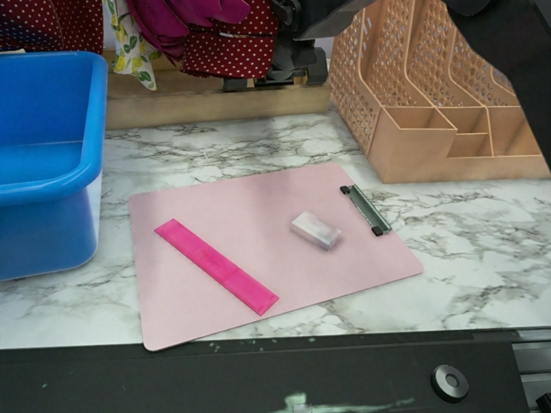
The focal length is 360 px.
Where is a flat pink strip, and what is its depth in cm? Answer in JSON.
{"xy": [254, 292], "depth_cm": 36.6}
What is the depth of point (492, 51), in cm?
25.1
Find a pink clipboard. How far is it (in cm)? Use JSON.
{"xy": [374, 249], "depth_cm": 42.6}
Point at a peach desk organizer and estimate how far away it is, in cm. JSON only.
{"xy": [456, 148], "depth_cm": 54.1}
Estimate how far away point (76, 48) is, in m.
0.557
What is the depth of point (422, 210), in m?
0.490
